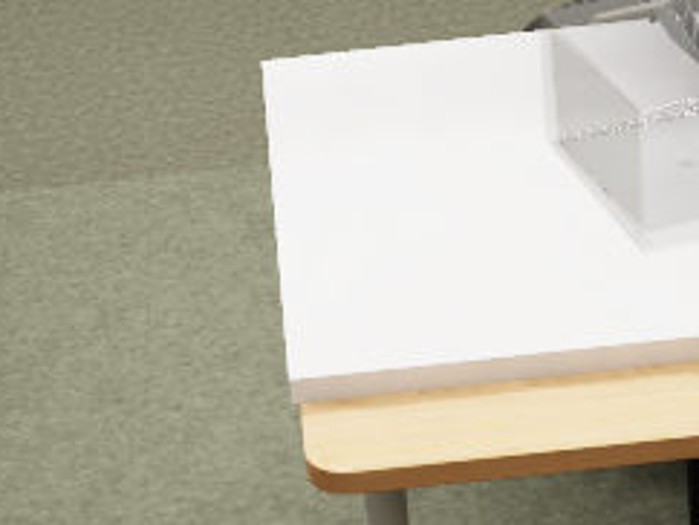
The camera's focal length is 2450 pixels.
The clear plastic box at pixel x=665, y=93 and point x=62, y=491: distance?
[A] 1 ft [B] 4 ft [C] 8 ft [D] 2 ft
B
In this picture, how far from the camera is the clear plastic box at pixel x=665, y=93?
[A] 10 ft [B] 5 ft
B
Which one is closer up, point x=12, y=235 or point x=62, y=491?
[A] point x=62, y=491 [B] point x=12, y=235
A
